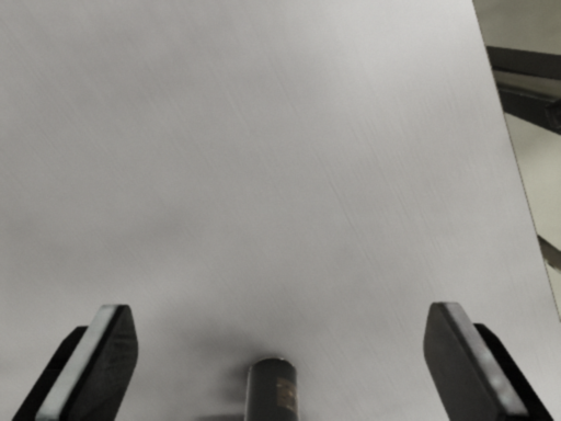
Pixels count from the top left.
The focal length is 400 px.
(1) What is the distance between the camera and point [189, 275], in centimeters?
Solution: ~29 cm
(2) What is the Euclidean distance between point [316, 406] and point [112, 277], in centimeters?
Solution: ~21 cm
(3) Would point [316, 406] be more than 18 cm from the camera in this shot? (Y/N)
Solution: Y
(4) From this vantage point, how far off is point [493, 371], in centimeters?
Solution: ~9 cm
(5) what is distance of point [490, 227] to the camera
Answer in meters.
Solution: ~0.27 m
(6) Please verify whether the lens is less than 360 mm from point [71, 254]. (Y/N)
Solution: Y
